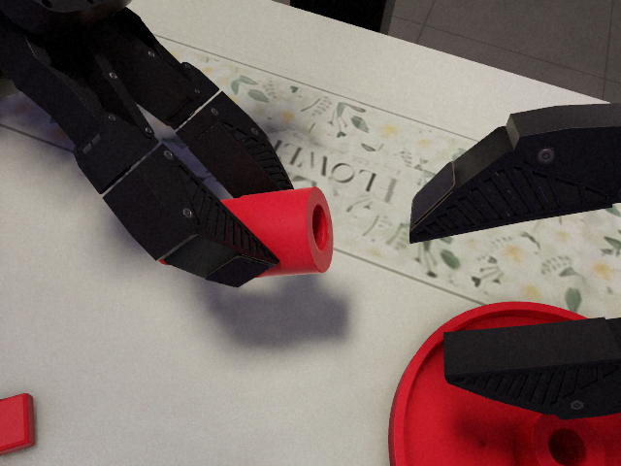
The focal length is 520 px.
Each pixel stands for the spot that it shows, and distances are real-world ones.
Straight-line distance, pixel <511, 392> to pixel <535, 15>: 194 centimetres.
The camera depth at pixel <511, 392> is 21 centimetres.
In this image, the depth of pixel <535, 15> is roughly 182 centimetres.
The distance between the lens and pixel <587, 354> is 20 centimetres.
From where the picture was taken, pixel <474, 23> is about 177 centimetres away.
